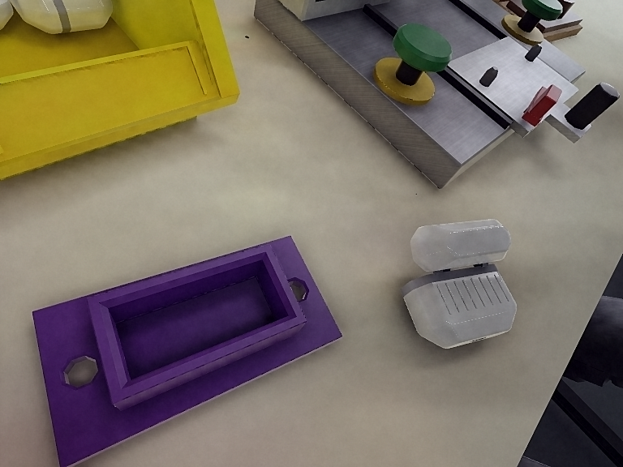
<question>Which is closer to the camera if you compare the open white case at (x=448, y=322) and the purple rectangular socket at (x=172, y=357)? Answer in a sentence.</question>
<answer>Comparing how far the open white case at (x=448, y=322) and the purple rectangular socket at (x=172, y=357) are from the camera, the nearer is the purple rectangular socket.</answer>
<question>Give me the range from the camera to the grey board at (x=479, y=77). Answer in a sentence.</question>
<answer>From where the picture was taken, the grey board at (x=479, y=77) is about 26.1 cm away.</answer>
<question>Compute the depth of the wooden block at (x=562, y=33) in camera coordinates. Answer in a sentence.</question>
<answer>The depth of the wooden block at (x=562, y=33) is 42.2 cm.</answer>
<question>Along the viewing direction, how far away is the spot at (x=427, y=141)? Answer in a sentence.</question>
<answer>The z-distance from the camera to the spot at (x=427, y=141) is 22.0 cm.</answer>
